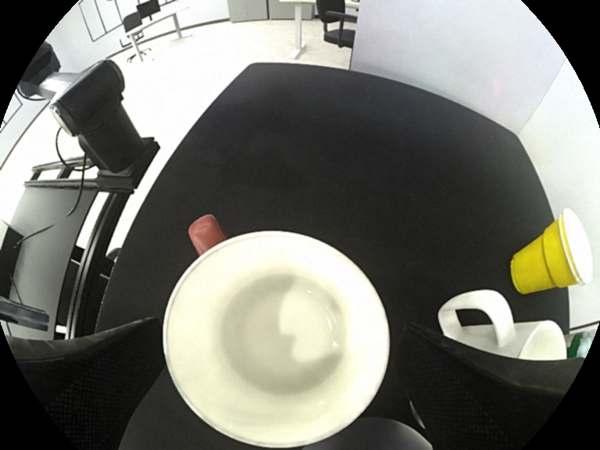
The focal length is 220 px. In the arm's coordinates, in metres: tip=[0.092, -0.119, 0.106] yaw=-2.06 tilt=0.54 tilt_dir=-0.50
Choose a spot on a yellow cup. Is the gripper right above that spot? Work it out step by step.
Yellow cup: pixel (530, 273)
Spot straight below the gripper: (285, 339)
Gap right in the picture ≈ 0.237 m
Gap up in the picture ≈ 0.022 m
Picture right, in the arm's axes = (cos(yaw), sin(yaw)) = (cos(-2.06), sin(-2.06)) = (-0.470, -0.883)
Picture up, in the arm's axes = (-sin(yaw), cos(yaw)) = (0.883, -0.470)
Move = gap right × picture right + gap up × picture up = 0.237 × (-0.470, -0.883) + 0.022 × (0.883, -0.470) = (-0.092, -0.220) m
Goal = tip + move = (0.092, -0.119) + (-0.092, -0.220) = (0.000, -0.339) m
Distance to move = √((-0.092)² + (-0.220)²) = 0.238 m
Lined up (within 0.02 m)? 0.238 ≥ 0.02, so no
